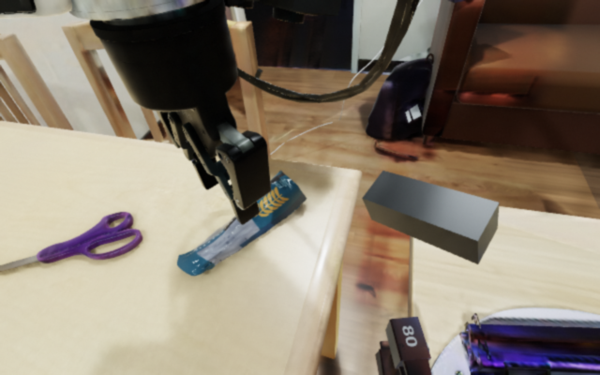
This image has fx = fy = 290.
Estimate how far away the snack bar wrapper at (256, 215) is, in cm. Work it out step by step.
Real size ≈ 15.2 cm
Edge pixels: (188, 274), (295, 183)
Size in the image = √((295 - 188)² + (274 - 183)²) = 140 px
Distance = focal length × real size / size in the image = 290 × 15.2 / 140 = 31.5 cm
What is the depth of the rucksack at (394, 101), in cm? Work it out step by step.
Real size ≈ 27.2 cm
Edge pixels: (376, 98), (423, 106)
Size in the image = √((423 - 376)² + (106 - 98)²) = 48 px
Distance = focal length × real size / size in the image = 290 × 27.2 / 48 = 164.3 cm
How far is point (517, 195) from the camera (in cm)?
131.5
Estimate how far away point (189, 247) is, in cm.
34.6
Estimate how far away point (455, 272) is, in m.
0.284
